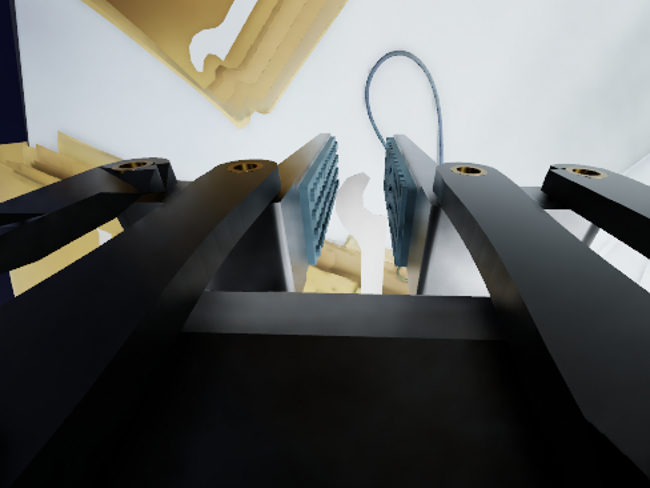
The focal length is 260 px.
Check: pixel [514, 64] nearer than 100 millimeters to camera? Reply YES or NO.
NO.
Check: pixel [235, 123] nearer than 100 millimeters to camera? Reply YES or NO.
NO.
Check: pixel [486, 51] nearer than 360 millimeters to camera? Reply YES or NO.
YES.
